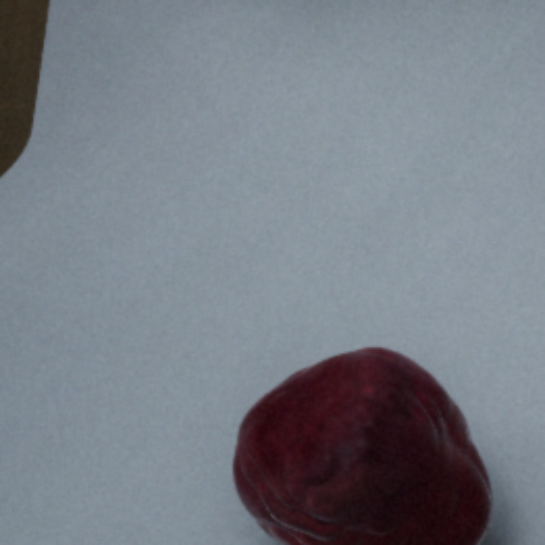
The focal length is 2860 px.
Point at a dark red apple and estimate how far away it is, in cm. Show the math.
Location: (348, 487)
Opposite edges: (256, 520), (469, 429)
Apparent size = sqrt((469 - 256)^2 + (520 - 429)^2) = 232 px
True size: about 7.4 cm
Distance from the camera = focal length * true size / apparent size = 2860 * 7.4 / 232 = 91.2 cm
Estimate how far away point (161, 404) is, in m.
0.99
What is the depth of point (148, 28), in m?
1.14
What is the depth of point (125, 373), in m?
1.00
